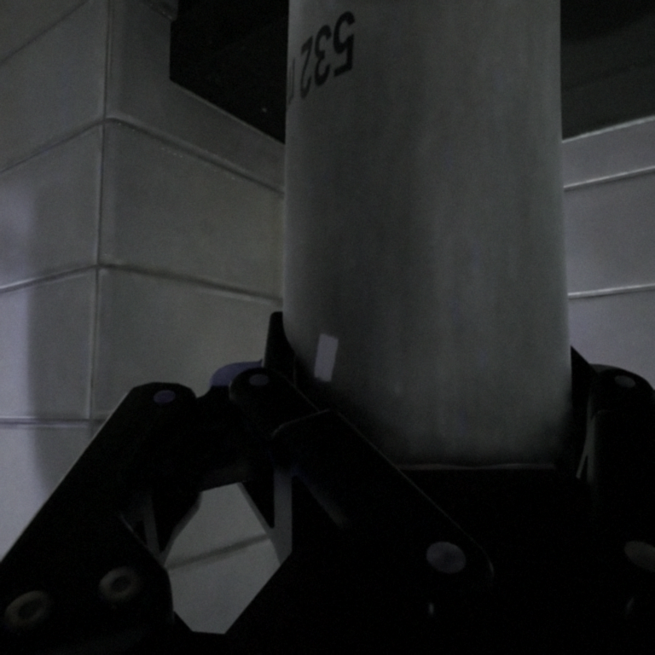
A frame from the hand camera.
The 3D distance between pixel <1, 186> and pixel <368, 645> comes to 35.7 centimetres.
The image puts pixel <484, 323> at a depth of 10.8 centimetres.
The distance separating pixel <159, 592> and pixel <646, 423> is roughly 8.3 centimetres.
The distance from the camera to pixel <182, 344> minus the distance to pixel <159, 592> comes out to 22.7 centimetres.
The estimated depth of pixel <189, 611> from the camera is 28.5 centimetres.
The depth at pixel <1, 186> is 33.2 centimetres.
From the camera's viewpoint, the closer of pixel <368, 645> and pixel <646, 423> is pixel <368, 645>.
